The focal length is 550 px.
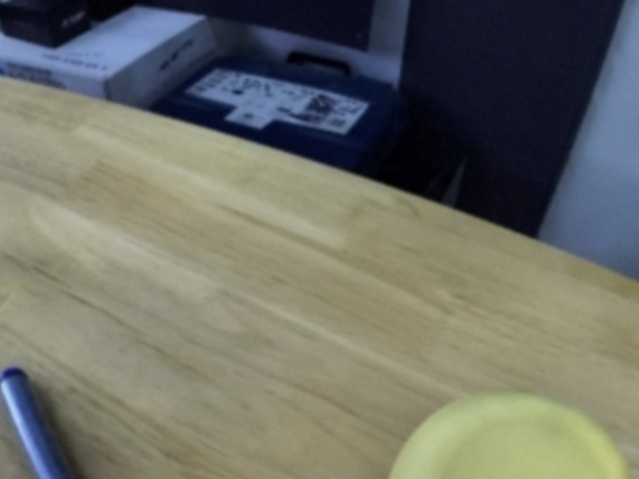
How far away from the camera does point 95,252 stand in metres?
0.33

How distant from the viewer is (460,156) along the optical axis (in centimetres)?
90.0

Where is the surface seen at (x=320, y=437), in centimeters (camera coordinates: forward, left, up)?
(24.6, 0.0, -9.3)

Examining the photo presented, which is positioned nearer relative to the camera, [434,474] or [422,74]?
[434,474]

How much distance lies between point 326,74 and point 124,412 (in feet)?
2.58

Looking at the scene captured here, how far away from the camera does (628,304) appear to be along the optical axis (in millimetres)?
302

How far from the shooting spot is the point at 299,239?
1.107 ft

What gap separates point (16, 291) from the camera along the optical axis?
12.16 inches

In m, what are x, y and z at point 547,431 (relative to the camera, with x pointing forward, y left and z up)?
(0.159, -0.074, -0.061)

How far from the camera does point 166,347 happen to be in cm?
28.2

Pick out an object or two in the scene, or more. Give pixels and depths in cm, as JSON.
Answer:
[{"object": "blue marker", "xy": [43, 439], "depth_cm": 22.4}, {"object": "black box", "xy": [33, 12], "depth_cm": 83.3}]

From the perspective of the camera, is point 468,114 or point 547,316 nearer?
point 547,316

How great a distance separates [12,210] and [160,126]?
0.14 metres

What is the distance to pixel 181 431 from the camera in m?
0.25

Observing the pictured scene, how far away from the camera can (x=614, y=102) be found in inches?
30.29

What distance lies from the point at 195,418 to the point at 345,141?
22.91 inches

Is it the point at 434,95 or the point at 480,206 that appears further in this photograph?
the point at 480,206

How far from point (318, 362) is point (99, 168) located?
0.770ft
